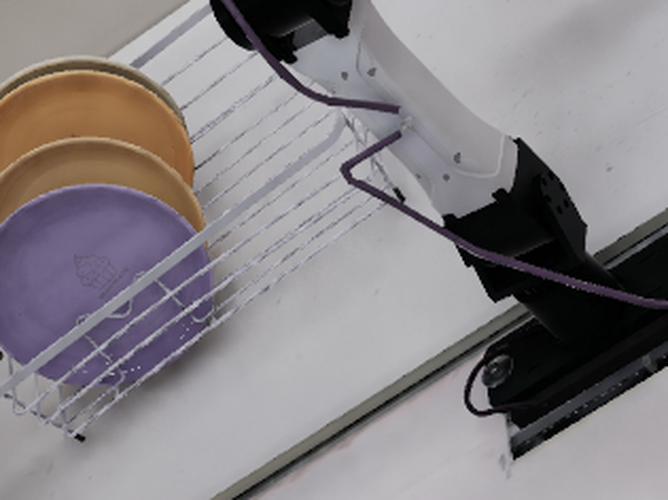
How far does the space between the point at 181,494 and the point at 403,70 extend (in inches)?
20.95

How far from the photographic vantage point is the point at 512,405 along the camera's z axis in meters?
2.462

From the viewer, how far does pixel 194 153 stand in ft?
9.954

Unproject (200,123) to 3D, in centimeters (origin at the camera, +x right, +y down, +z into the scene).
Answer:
(-12.3, -11.7, 305.9)

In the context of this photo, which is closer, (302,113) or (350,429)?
(350,429)

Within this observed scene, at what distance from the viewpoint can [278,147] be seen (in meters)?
2.943

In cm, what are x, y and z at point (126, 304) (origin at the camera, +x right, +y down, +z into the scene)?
(-17.6, 4.6, 280.8)

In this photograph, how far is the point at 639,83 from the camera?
8.659ft

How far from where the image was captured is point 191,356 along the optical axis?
2.829m

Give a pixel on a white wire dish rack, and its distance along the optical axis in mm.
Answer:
[327,143], 2670 mm

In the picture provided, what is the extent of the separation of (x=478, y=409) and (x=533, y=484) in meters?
0.115

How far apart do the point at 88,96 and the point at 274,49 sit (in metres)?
0.625

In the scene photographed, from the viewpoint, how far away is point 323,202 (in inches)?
111.82

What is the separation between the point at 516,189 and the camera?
2381 millimetres

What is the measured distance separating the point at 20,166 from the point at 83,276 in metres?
0.109

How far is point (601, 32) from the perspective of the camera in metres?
2.719
